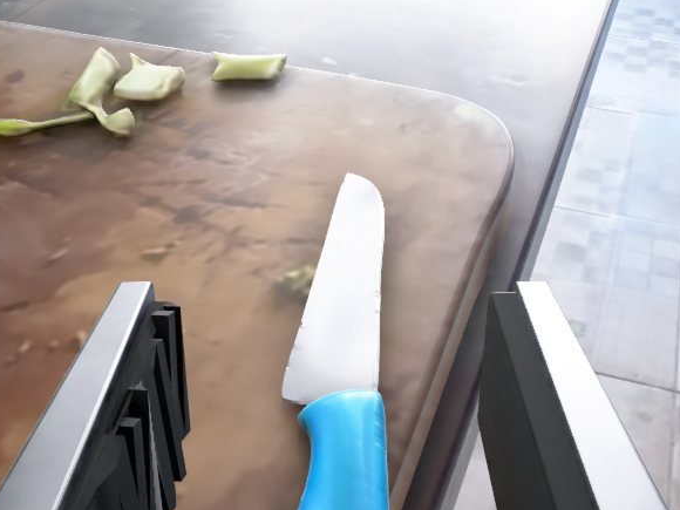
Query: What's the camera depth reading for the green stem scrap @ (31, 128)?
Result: 290 mm
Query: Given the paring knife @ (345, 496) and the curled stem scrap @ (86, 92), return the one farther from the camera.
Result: The curled stem scrap
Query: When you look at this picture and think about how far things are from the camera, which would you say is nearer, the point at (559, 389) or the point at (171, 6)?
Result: The point at (559, 389)
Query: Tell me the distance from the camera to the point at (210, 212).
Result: 256 mm
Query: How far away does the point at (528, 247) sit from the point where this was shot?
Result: 285 mm
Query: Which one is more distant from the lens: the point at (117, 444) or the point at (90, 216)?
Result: The point at (90, 216)
